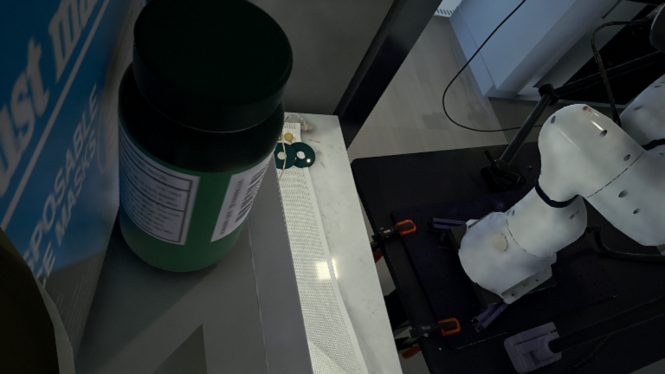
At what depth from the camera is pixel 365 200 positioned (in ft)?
3.531

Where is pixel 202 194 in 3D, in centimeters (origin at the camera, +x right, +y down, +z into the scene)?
(-3.9, 0.2, 15.2)

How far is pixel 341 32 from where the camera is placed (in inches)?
33.75

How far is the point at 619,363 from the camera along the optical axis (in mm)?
1077

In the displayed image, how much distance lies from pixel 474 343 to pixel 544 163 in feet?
1.254

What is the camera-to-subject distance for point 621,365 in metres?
1.075

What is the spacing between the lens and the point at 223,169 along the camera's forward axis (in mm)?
143

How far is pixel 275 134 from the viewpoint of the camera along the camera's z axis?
152mm

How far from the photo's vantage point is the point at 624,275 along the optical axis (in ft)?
4.021

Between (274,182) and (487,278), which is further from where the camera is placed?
(487,278)

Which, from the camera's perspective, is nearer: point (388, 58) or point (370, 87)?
point (388, 58)

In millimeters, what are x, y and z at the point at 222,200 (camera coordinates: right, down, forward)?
(-35, 4, 159)

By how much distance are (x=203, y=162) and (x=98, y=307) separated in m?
0.090

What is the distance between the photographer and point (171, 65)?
0.403ft

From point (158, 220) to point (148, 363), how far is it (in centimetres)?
5.8

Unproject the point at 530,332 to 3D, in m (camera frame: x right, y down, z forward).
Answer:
(0.383, 0.282, 0.974)

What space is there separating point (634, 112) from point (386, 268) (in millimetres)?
1290

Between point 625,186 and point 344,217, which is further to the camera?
point 344,217

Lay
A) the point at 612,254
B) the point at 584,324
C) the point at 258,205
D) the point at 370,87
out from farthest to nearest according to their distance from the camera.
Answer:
the point at 612,254 → the point at 584,324 → the point at 370,87 → the point at 258,205

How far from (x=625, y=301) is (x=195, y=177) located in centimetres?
129.4

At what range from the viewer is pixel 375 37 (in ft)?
2.994

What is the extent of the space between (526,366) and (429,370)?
185 mm

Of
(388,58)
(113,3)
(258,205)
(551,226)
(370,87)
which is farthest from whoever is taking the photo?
(370,87)
